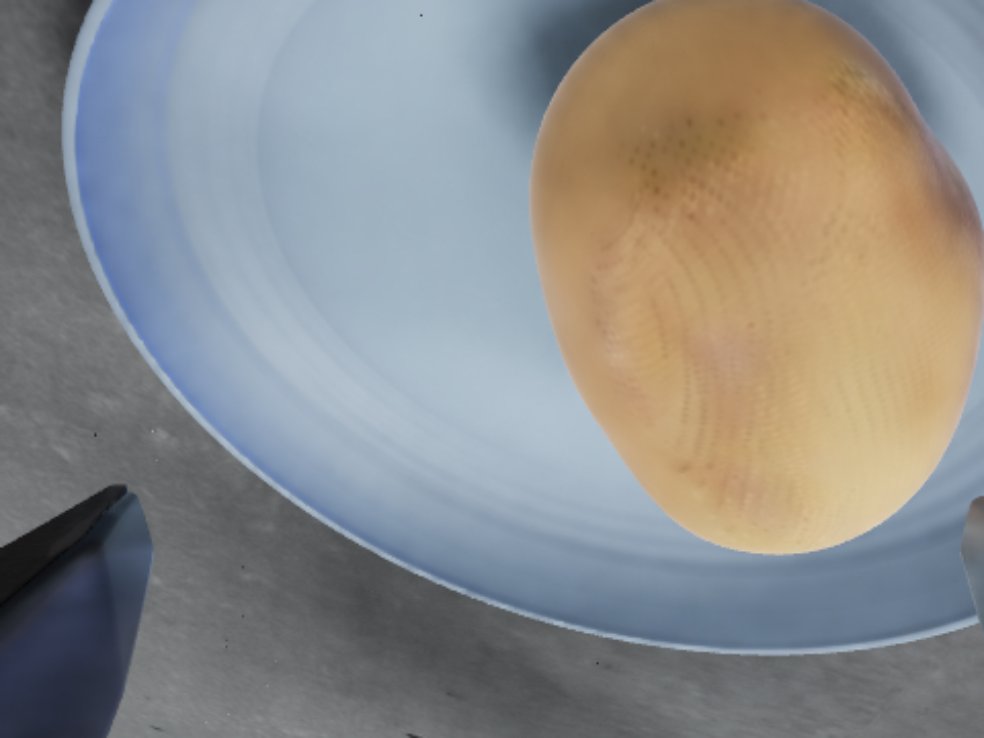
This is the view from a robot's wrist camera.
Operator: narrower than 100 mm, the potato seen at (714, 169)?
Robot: yes
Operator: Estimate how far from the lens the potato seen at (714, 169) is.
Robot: 157 mm
